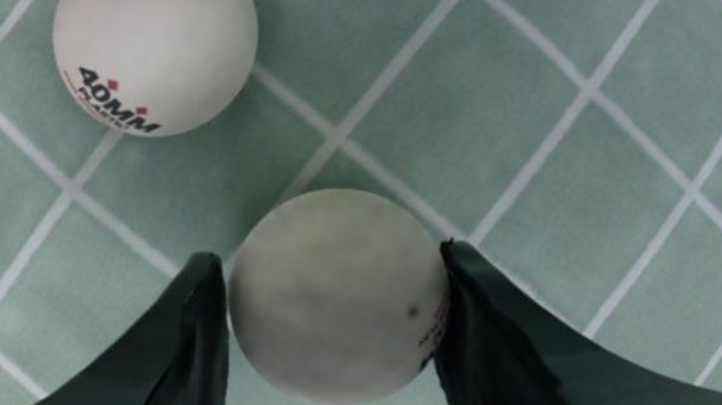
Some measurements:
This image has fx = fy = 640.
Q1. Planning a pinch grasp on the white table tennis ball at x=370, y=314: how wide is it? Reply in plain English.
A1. Maybe 3.7 centimetres.

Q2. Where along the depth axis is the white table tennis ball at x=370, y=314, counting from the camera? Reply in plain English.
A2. Roughly 9.5 centimetres.

